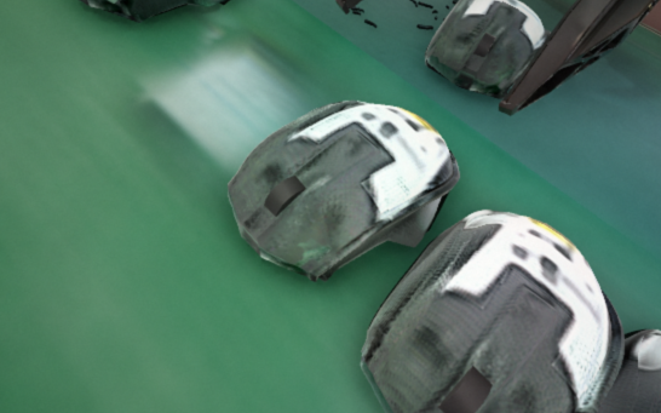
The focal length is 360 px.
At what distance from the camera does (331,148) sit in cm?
13.3

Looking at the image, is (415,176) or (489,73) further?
(489,73)

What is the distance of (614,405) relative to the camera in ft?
0.35

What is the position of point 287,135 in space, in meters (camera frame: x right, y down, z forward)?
(-0.017, -0.029, 0.147)

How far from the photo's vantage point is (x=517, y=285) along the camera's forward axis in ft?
0.37

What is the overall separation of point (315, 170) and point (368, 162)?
0.02 metres

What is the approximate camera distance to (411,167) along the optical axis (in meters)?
0.14

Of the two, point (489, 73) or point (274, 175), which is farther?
point (489, 73)

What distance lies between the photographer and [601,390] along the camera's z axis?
0.335ft

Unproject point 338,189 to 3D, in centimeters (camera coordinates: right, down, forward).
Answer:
(0.3, -0.6, 12.9)

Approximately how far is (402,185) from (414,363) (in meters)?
0.06

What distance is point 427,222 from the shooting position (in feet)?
0.52

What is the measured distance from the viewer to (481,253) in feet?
0.40

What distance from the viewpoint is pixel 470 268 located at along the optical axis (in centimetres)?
11.9

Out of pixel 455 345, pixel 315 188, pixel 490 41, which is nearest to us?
pixel 455 345

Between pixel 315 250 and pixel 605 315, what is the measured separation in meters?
0.10

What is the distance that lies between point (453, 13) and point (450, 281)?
194 mm
